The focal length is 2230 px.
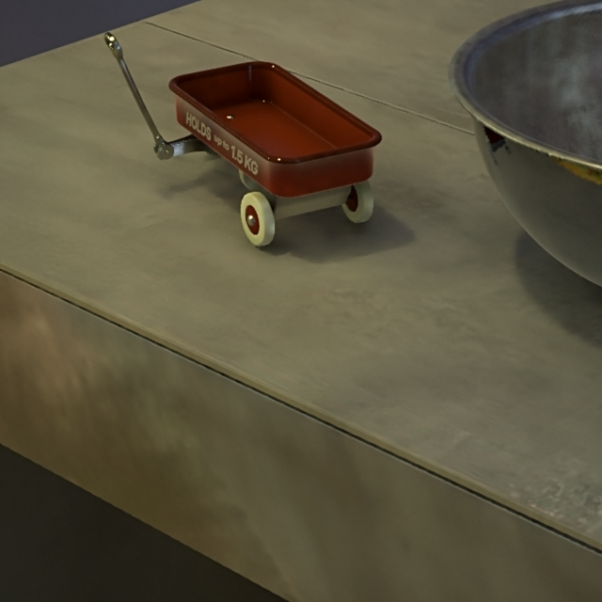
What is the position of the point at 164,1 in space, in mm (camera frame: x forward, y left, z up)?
(1412, 87, 190)

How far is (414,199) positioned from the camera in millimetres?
903

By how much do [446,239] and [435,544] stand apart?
0.570 ft

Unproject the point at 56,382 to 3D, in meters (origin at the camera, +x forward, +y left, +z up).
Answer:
(0.854, 0.094, -0.031)

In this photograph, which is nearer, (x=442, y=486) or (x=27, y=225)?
(x=442, y=486)

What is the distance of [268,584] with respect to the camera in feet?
2.64

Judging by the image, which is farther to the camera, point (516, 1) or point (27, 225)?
point (516, 1)

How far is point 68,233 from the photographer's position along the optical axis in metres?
0.87

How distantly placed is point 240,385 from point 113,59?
1.034ft

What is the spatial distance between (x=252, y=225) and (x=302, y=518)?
135 mm

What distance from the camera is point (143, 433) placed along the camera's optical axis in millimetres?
825

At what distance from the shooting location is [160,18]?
3.603 ft

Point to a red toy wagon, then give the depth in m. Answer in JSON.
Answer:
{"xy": [317, 141], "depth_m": 0.891}

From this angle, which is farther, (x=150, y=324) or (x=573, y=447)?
(x=150, y=324)

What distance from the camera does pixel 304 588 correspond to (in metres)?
0.79

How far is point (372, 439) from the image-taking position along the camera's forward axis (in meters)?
0.73

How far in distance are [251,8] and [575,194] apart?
38.5 cm

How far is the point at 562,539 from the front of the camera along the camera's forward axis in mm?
688
